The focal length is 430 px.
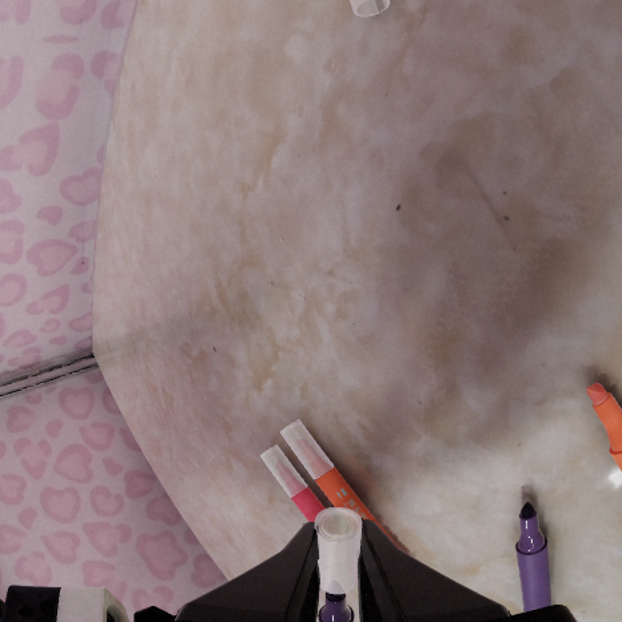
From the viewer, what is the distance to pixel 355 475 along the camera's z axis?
0.798ft

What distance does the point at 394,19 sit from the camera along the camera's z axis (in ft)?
0.44

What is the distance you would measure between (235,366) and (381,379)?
13.3 cm

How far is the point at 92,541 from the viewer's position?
583mm

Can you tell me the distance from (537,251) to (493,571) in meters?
0.18

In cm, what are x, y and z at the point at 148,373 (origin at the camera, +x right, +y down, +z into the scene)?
(-18.5, 7.5, 46.4)

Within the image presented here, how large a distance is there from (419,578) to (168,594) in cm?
70.6

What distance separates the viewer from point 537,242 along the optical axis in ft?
0.42

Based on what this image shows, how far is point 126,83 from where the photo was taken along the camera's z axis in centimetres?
32.0

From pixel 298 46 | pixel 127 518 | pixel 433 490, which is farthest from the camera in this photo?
pixel 127 518

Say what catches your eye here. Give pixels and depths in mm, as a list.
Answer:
- pen cap (291, 481): 277 mm

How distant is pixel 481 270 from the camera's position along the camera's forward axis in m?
0.15

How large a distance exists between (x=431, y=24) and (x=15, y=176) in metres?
0.45

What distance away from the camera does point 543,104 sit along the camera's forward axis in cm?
11.0

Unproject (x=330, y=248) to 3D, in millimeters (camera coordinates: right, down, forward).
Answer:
(9, -29, 200)

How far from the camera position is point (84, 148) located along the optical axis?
411mm

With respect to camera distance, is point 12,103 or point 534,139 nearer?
point 534,139

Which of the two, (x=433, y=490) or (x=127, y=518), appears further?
(x=127, y=518)
